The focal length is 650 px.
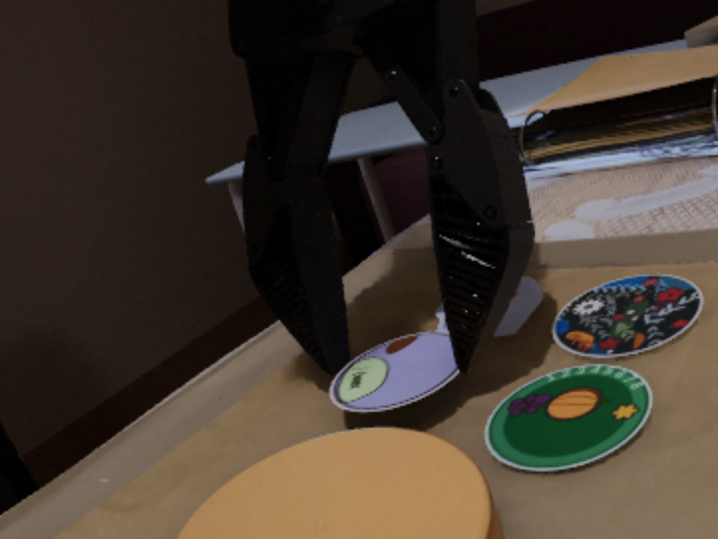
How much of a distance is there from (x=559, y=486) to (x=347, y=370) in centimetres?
10.3

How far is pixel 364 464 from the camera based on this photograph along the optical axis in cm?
18.5

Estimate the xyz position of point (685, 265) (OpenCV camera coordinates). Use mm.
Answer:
(140, 1, 253)

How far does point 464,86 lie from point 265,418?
0.156 m

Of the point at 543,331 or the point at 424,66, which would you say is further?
the point at 543,331

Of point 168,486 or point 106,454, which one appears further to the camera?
point 106,454

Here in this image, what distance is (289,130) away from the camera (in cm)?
23.9

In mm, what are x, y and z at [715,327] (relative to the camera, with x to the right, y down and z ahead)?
(125, 24, 205)

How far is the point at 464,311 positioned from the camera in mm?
210

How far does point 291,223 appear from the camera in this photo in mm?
242

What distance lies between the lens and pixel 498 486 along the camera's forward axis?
0.590 feet

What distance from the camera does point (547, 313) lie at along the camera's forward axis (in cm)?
26.4

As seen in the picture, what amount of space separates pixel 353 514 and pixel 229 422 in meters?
0.118

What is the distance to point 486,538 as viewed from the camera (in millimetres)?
142

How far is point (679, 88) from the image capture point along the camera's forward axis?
0.487 metres

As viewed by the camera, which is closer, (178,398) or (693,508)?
(693,508)

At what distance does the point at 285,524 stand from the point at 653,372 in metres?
0.126
